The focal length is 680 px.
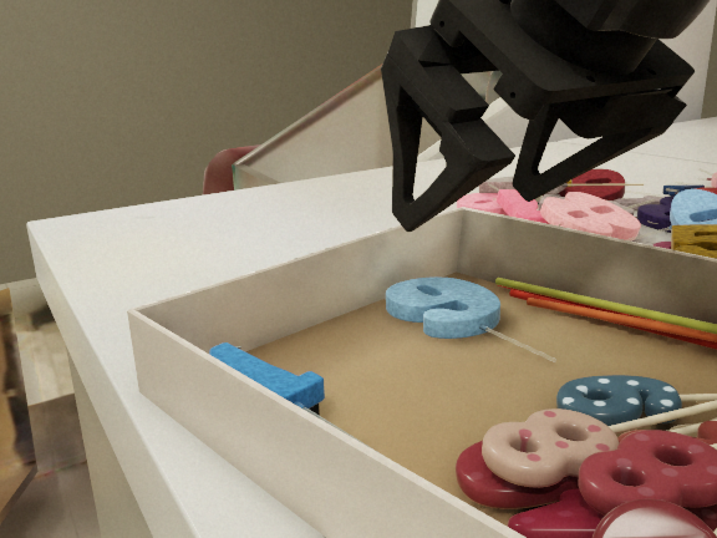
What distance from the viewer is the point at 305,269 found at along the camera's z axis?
381 mm

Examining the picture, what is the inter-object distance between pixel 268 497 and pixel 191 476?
3.5cm

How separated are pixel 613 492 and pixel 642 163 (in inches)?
27.69

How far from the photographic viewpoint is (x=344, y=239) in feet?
1.86

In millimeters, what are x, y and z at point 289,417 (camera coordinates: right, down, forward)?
(-23, 50, 228)

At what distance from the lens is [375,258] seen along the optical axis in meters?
0.42

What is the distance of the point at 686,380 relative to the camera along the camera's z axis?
1.062ft

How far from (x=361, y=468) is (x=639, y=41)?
7.26 inches

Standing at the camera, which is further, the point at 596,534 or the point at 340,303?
the point at 340,303

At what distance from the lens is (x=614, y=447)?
9.29 inches

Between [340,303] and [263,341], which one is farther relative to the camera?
[340,303]

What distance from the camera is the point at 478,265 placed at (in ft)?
1.51

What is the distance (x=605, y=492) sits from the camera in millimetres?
206

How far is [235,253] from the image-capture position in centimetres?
54.0

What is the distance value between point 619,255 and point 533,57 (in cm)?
17.4

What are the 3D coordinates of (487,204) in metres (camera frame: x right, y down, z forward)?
(0.115, -0.058, 0.615)

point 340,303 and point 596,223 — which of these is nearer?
point 340,303
